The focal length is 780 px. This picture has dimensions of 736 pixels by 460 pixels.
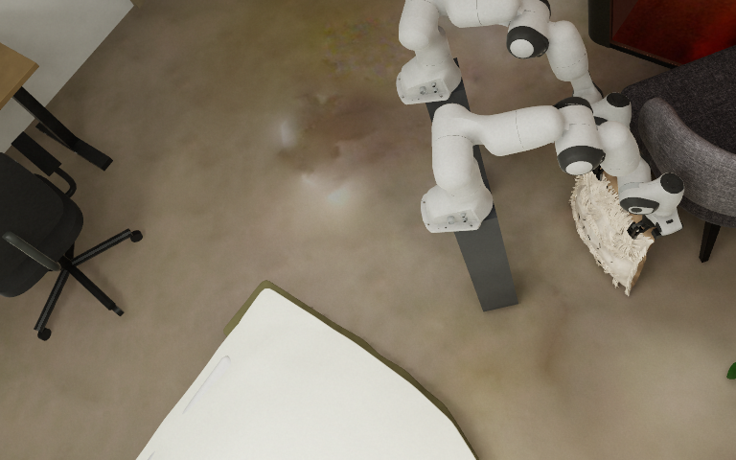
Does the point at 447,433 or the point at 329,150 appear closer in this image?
the point at 447,433

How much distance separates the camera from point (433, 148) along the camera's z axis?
2.097 metres

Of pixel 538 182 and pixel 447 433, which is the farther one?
pixel 538 182

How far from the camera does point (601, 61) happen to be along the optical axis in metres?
3.397

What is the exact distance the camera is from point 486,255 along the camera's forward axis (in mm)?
2586

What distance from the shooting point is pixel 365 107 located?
11.869 ft

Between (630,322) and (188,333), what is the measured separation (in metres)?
1.803

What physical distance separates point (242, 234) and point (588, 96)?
1676 millimetres

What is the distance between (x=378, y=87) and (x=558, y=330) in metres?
1.440

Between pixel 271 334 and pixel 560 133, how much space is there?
5.257 feet

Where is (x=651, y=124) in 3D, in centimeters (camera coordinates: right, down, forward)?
(89.1, -33.3, 244.0)

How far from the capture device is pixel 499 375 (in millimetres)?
2906

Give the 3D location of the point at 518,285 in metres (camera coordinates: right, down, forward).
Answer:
(0.592, 0.216, 3.043)

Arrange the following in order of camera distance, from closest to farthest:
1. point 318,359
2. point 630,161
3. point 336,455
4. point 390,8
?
point 630,161
point 336,455
point 318,359
point 390,8

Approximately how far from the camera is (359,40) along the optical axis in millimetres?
3807

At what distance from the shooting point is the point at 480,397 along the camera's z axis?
9.476 ft

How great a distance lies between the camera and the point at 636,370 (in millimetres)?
2787

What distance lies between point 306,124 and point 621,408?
1.883m

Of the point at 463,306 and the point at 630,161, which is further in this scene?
the point at 463,306

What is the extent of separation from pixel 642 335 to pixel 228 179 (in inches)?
76.55

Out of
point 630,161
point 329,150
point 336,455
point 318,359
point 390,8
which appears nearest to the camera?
point 630,161

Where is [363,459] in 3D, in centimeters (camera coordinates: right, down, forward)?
(-1.5, 80.6, 272.3)

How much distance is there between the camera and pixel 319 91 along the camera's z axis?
3732 mm
